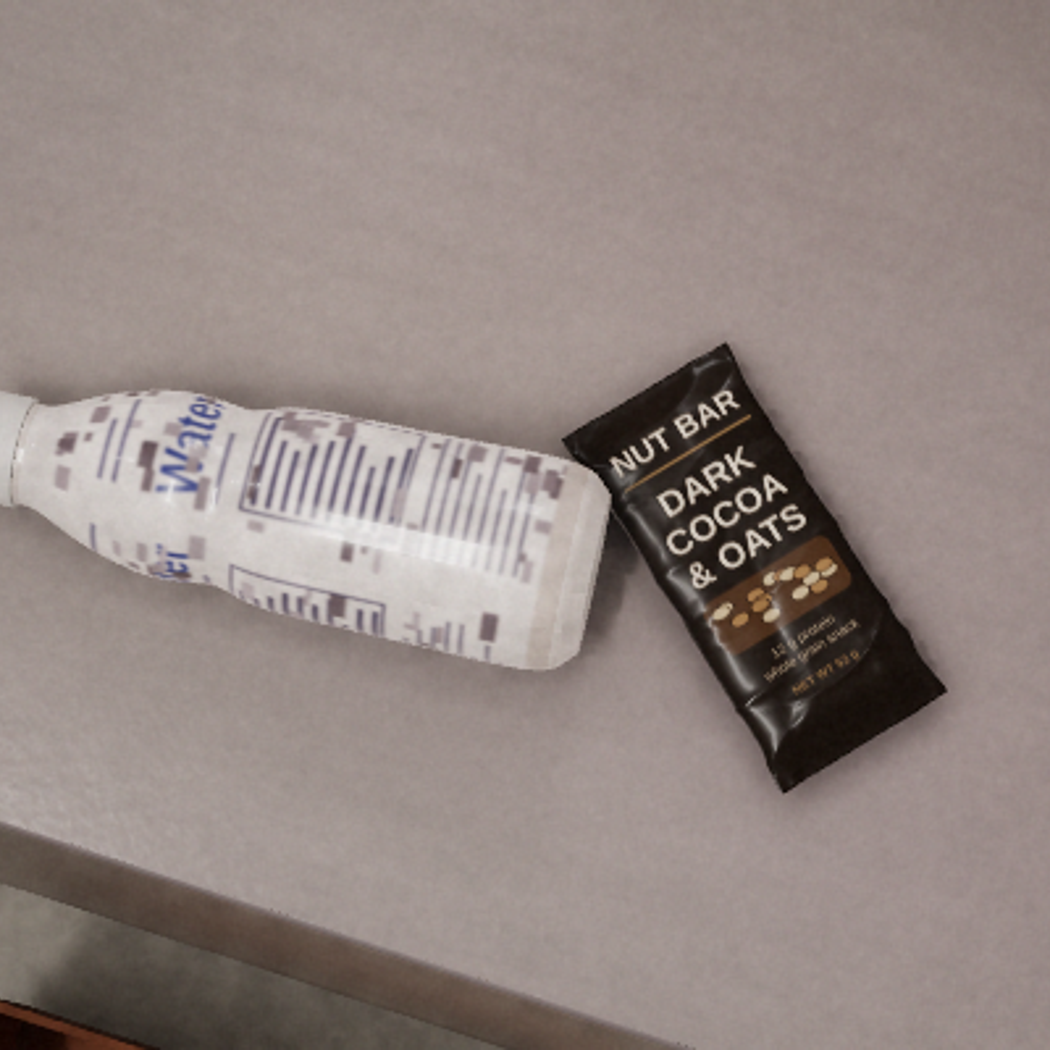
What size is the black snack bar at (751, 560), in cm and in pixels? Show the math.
Real size ~ 13.2 cm
Endpoints: (645, 391), (865, 742)
Apparent size = sqrt((865 - 645)**2 + (742 - 391)**2) = 414 px
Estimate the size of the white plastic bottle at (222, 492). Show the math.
Real size ~ 18.2 cm
Endpoints: (15, 447), (595, 575)
Apparent size = sqrt((595 - 15)**2 + (575 - 447)**2) = 594 px
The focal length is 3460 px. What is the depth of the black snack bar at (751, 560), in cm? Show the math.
Depth = focal length * real size / apparent size = 3460 * 13.2 / 414 = 110.3 cm
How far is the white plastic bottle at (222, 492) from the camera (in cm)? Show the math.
Depth = focal length * real size / apparent size = 3460 * 18.2 / 594 = 106.0 cm
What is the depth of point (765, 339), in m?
1.123
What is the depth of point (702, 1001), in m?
1.088
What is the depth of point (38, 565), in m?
1.094
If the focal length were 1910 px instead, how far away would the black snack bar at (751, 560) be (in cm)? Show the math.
Depth = focal length * real size / apparent size = 1910 * 13.2 / 414 = 60.9 cm
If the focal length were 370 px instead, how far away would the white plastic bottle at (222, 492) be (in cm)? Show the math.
Depth = focal length * real size / apparent size = 370 * 18.2 / 594 = 11.3 cm
